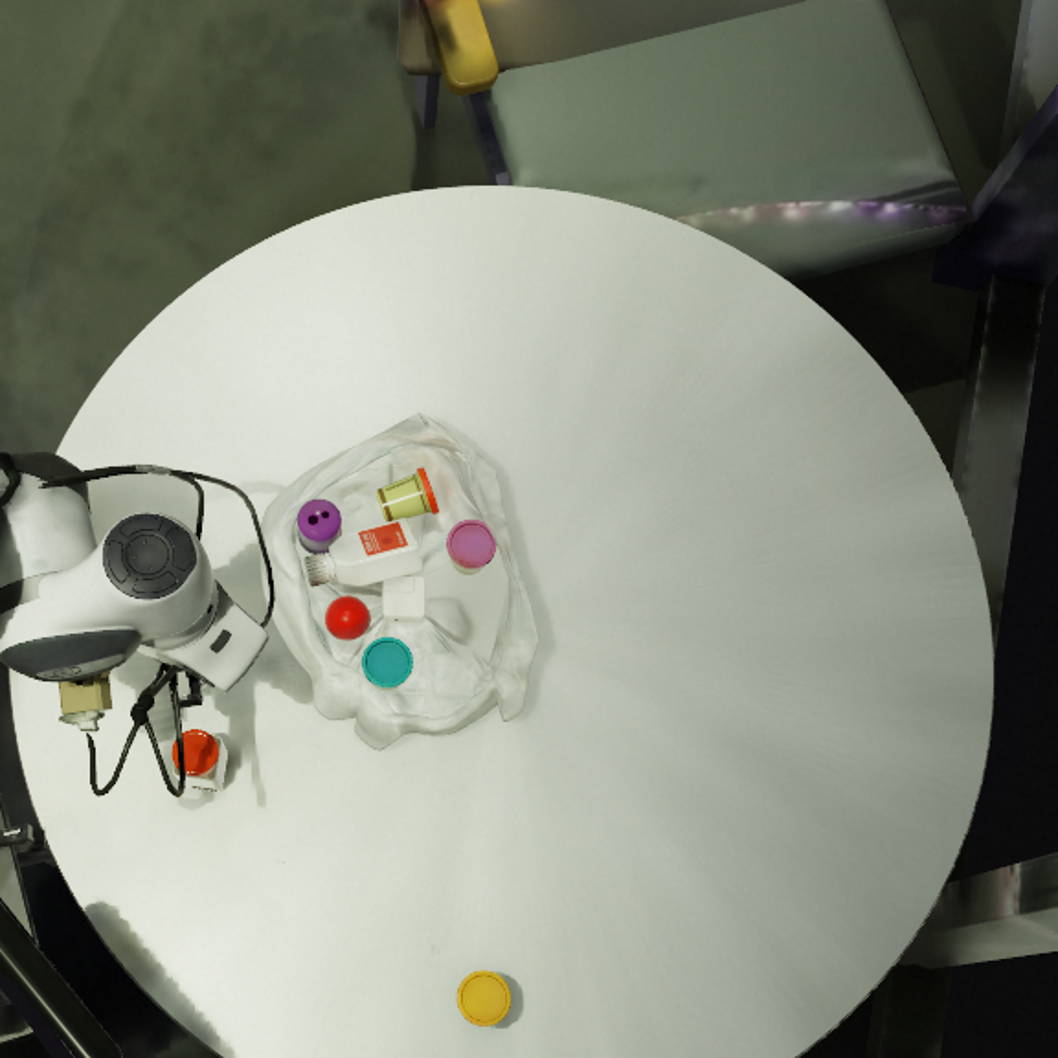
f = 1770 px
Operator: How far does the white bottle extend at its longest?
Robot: approximately 0.3 ft
